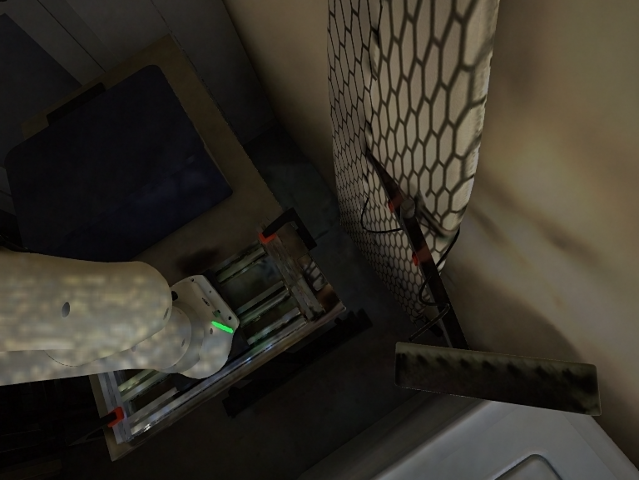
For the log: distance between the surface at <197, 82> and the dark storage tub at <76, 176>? 20.7 inches
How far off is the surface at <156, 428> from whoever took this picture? 30.0 inches
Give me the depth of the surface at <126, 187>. 29.0 inches
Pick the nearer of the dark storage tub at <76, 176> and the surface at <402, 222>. the surface at <402, 222>
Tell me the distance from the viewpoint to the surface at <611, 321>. 16.3 inches
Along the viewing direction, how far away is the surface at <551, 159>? 13.8 inches
